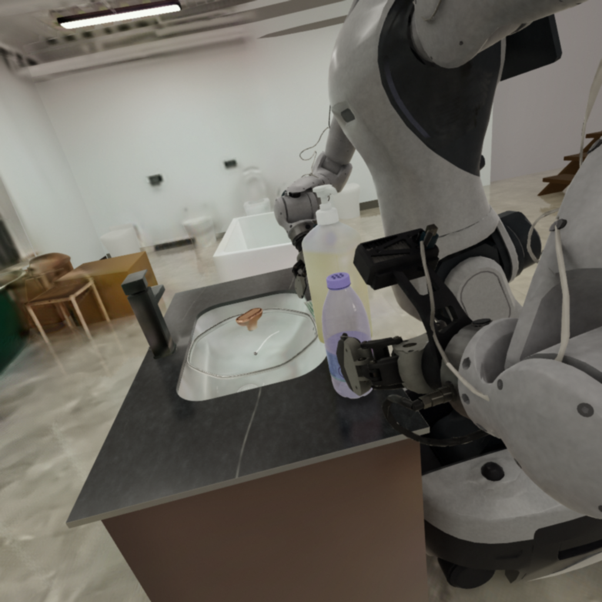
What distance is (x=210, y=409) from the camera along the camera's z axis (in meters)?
0.592

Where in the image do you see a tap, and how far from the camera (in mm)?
[139, 284], 726 mm

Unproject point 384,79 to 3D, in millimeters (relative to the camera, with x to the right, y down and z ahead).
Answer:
(132, -351, 558)

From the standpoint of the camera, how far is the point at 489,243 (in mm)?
769

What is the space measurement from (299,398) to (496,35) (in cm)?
55.9

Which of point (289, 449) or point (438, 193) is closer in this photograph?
point (289, 449)

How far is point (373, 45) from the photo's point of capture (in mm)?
541

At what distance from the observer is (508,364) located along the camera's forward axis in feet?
0.701

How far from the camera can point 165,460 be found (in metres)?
0.506

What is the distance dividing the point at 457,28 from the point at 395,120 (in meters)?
0.184

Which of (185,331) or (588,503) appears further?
(185,331)

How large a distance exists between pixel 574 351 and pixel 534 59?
27.16 inches

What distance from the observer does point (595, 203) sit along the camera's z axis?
180mm

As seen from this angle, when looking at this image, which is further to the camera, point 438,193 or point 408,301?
point 408,301

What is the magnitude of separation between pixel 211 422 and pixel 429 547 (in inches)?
28.13

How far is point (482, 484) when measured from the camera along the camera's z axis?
806mm

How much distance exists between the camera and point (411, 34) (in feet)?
1.702

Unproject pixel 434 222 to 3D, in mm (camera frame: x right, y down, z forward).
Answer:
(258, -151, 681)
